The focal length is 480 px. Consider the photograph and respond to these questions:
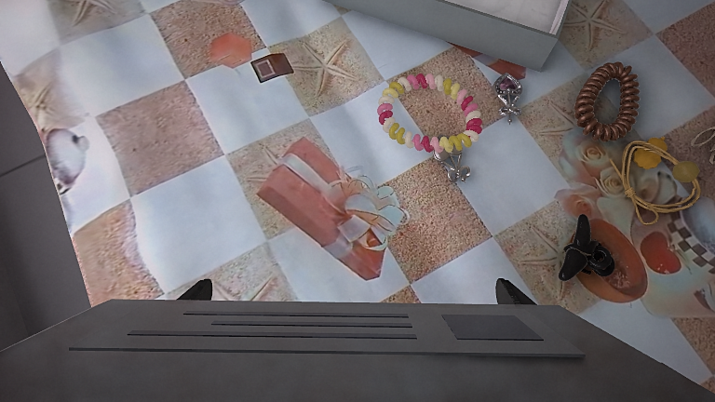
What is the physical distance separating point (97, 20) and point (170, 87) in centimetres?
8.4

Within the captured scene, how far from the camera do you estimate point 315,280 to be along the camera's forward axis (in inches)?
11.77

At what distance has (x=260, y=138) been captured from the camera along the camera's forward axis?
0.331 m

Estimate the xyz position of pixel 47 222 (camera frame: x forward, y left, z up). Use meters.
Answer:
(0.870, 0.565, -0.040)

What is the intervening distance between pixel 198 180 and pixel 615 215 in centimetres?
27.7

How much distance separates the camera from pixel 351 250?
30.7 centimetres

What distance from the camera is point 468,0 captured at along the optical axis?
36.8 centimetres

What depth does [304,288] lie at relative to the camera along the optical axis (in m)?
0.297

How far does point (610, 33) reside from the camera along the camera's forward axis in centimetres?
36.0

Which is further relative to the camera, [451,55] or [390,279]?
[451,55]

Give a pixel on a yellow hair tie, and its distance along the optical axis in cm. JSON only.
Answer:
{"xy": [645, 154], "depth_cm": 32.4}

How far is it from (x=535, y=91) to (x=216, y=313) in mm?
349

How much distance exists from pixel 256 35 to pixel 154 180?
0.134 meters

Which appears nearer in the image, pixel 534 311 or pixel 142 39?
pixel 534 311

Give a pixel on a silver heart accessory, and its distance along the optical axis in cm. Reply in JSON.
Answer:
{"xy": [517, 89], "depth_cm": 33.9}

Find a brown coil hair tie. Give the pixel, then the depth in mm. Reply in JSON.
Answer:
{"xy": [607, 71], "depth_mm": 335}

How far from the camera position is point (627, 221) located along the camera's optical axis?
1.027 ft

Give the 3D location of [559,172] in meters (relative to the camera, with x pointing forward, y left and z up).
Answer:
(0.325, -0.138, 0.019)

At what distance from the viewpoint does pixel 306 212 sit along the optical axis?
0.313 m

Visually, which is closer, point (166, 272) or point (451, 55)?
point (166, 272)
